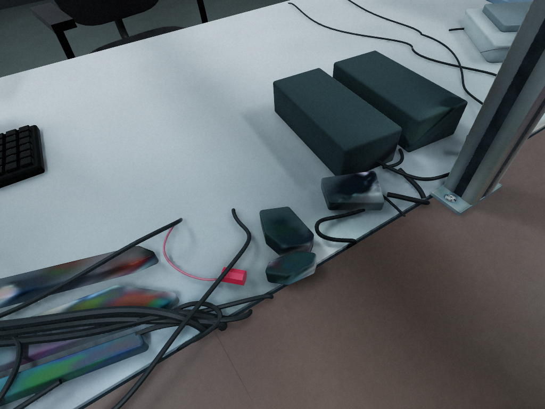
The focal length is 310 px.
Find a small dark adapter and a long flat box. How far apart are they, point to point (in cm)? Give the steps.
Small dark adapter: at (293, 269), depth ≈ 31.0 cm
Long flat box: at (102, 358), depth ≈ 27.0 cm
Difference across the image ≈ 18.1 cm
Depth difference = 31.0 − 27.0 = 4.0 cm
Distance = √(difference across the image² + depth difference²) = √(18.1² + 4.0²) = 18.5 cm
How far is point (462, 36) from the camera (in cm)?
69.1
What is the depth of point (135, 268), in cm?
33.6
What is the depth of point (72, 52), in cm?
116.1
